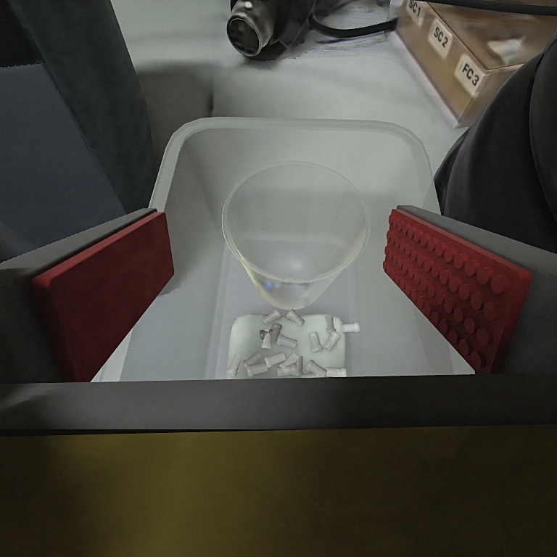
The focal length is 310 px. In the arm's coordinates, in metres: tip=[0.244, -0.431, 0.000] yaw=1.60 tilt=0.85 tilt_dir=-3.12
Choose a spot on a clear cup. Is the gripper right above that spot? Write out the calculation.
Clear cup: at (328, 217)
Spot straight below the gripper: (277, 293)
Offset right in the image ≈ 0.029 m
Offset up in the image ≈ 0.041 m
Image right, in the arm's axes = (cos(yaw), sin(yaw)) = (cos(1.60), sin(1.60)) = (-0.029, 1.000)
Image up, in the arm's axes = (-sin(yaw), cos(yaw)) = (-1.000, -0.029)
Move = offset right · image right + offset up · image up = 0.029 · (-0.029, 1.000) + 0.041 · (-1.000, -0.029) = (-0.042, 0.028) m
Goal = tip + move = (0.244, -0.431) + (-0.042, 0.028) = (0.202, -0.403) m
Distance to move = √((-0.042)² + 0.028²) = 0.050 m
Lined up (within 0.02 m)? 0.050 ≥ 0.02, so no
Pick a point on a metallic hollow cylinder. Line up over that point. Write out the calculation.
Metallic hollow cylinder: at (254, 19)
Spot straight below the gripper: (277, 293)
Offset right in the image ≈ -0.012 m
Offset up in the image ≈ 0.239 m
Image right, in the arm's axes = (cos(yaw), sin(yaw)) = (cos(1.60), sin(1.60)) = (-0.029, 1.000)
Image up, in the arm's axes = (-sin(yaw), cos(yaw)) = (-1.000, -0.029)
Move = offset right · image right + offset up · image up = -0.012 · (-0.029, 1.000) + 0.239 · (-1.000, -0.029) = (-0.239, -0.019) m
Goal = tip + move = (0.244, -0.431) + (-0.239, -0.019) = (0.005, -0.450) m
Distance to move = √((-0.239)² + (-0.019)²) = 0.240 m
Lined up to begin with (within 0.02 m)? 0.240 ≥ 0.02, so no
